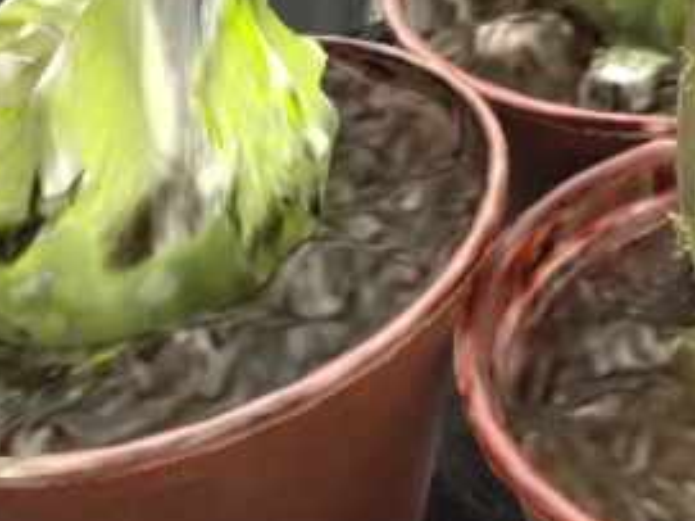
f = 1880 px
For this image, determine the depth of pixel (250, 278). 23.8 centimeters.
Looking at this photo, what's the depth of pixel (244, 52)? 23.3 centimeters.
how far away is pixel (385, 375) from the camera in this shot 22.7 centimeters.
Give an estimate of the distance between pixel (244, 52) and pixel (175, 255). 2.7 centimeters.
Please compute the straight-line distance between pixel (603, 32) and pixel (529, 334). 6.7 centimeters.
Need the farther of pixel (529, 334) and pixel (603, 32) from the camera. Pixel (603, 32).
